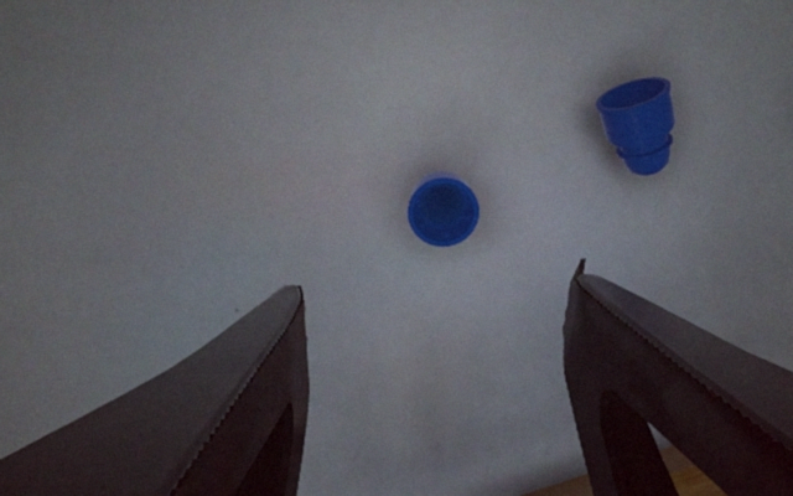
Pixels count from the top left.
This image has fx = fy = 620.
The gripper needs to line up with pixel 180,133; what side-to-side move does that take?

Left: 0.061 metres.

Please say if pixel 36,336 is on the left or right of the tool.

Left.

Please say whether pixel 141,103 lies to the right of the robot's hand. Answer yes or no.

No.

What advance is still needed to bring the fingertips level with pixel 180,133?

0.071 metres.

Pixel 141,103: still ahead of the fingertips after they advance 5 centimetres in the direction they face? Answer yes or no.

Yes.

